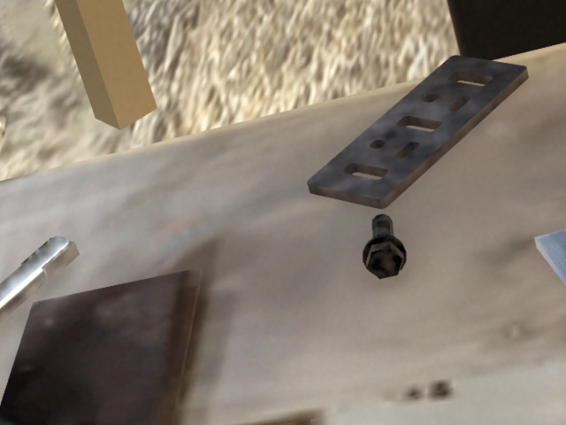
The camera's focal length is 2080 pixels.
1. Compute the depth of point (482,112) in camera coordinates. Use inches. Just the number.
21.8
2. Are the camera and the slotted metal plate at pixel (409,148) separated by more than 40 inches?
no
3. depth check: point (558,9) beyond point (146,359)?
yes
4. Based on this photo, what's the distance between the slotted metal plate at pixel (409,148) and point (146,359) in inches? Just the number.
3.9
